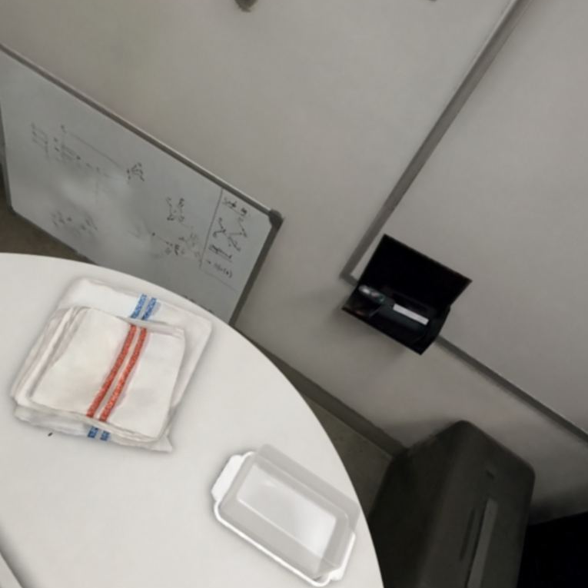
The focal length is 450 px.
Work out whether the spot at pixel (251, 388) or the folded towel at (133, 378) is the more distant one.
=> The spot at pixel (251, 388)
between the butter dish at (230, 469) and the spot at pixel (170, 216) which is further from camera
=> The spot at pixel (170, 216)
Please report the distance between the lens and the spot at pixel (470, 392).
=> 1.146 m
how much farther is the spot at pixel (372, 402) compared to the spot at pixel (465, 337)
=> 0.312 m
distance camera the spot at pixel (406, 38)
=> 0.759 m
